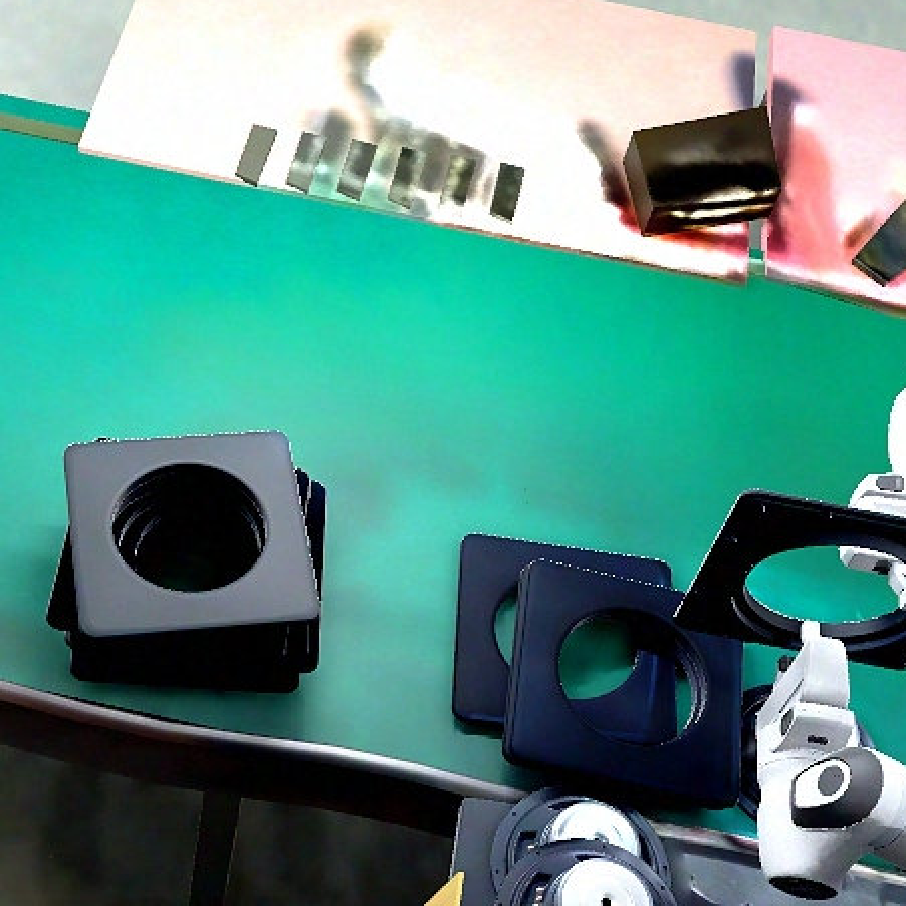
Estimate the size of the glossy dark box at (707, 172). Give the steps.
Physical span ≈ 22.9 cm
Edge pixels: (629, 187), (777, 160)
Apparent span = sqrt((777 - 629)^2 + (187 - 160)^2) = 150 px
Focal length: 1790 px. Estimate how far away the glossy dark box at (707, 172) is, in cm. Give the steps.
Depth = focal length * physical span / apparent span = 1790 * 22.9 / 150 = 273.3 cm
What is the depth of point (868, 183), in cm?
282.1
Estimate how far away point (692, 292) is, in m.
2.65
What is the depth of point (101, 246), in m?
2.59
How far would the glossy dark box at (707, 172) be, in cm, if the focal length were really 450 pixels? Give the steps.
Depth = focal length * physical span / apparent span = 450 * 22.9 / 150 = 68.7 cm
